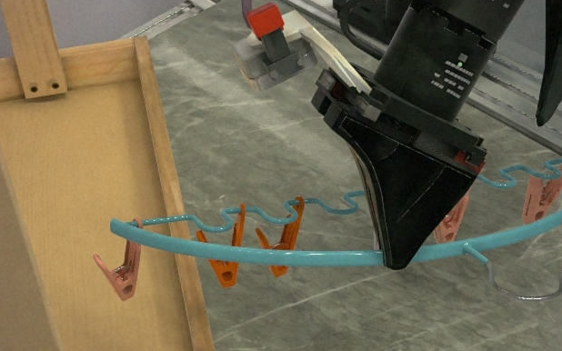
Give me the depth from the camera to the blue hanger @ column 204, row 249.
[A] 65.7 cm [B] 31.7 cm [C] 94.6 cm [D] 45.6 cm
A
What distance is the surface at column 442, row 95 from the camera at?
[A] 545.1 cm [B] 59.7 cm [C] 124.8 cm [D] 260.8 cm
B
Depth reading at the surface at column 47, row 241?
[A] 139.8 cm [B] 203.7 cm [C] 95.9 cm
C
